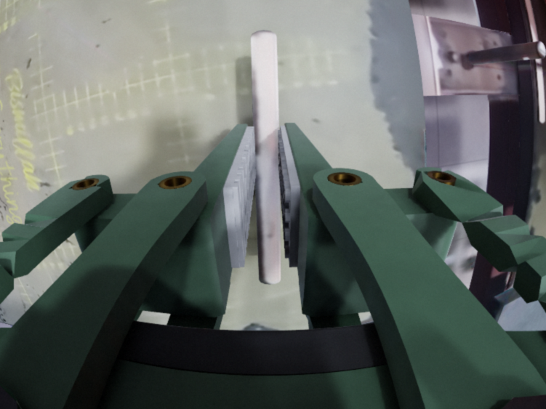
range to the rectangular plate at pixel 492,51 from gripper tips	182 millimetres
